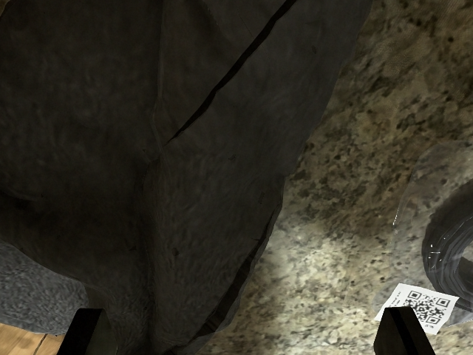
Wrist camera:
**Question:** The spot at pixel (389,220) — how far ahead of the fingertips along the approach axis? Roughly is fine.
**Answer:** 5 inches.

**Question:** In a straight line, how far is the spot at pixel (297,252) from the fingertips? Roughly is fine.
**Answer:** 6 inches.

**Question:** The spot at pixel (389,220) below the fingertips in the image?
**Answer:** Nope.

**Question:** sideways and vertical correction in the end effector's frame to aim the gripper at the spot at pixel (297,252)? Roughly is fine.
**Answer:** Right 2 inches, down 4 inches.

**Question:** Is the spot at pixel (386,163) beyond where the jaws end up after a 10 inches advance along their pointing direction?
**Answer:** Nope.

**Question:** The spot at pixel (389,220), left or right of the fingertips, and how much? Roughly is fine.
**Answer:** Right 4 inches.

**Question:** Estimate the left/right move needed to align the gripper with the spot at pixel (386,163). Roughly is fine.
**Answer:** Right 4 inches.

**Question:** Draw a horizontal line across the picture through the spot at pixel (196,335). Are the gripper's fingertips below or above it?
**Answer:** Above.

